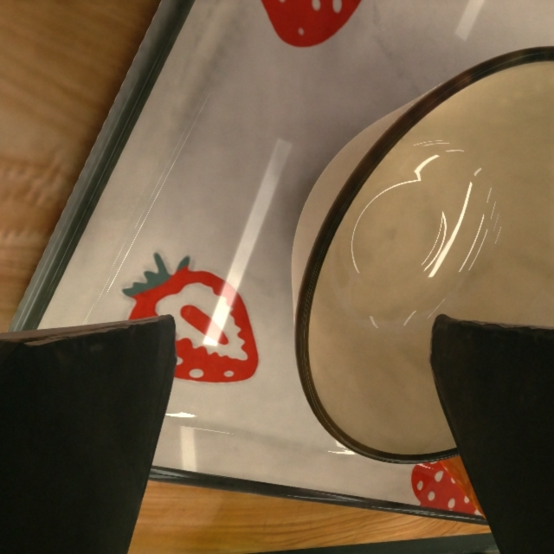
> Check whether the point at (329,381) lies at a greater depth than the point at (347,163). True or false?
True
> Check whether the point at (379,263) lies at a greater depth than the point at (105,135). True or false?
True
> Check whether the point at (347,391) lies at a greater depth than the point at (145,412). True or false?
True
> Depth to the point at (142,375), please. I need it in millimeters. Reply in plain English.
It's about 86 millimeters away.
